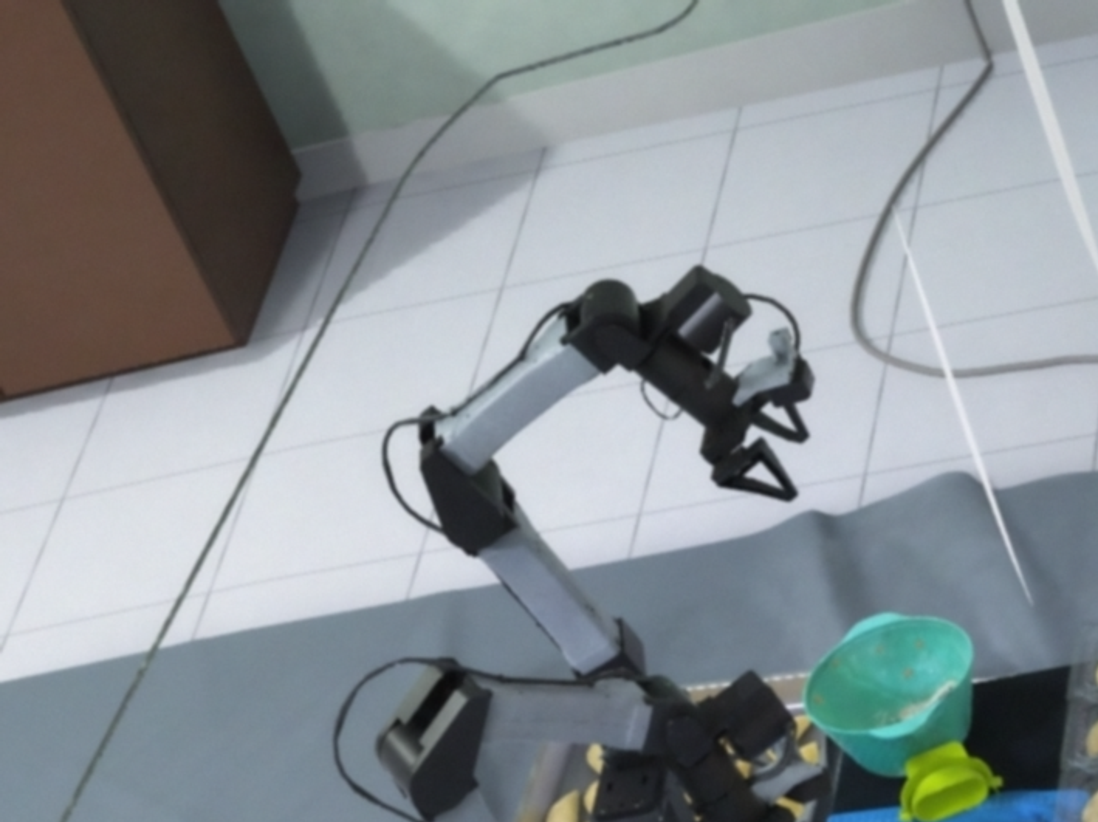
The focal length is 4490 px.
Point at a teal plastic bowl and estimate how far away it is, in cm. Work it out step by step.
Pixel: (869, 720)
Edge pixels: (844, 749), (963, 630)
Size in the image = √((963 − 844)² + (749 − 630)²) = 168 px
Real size ≈ 18.6 cm
Depth = focal length × real size ÷ size in the image = 4490 × 18.6 ÷ 168 = 497.1 cm
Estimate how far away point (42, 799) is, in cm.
570.5
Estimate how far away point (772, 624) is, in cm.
549.3
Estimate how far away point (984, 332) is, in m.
5.859
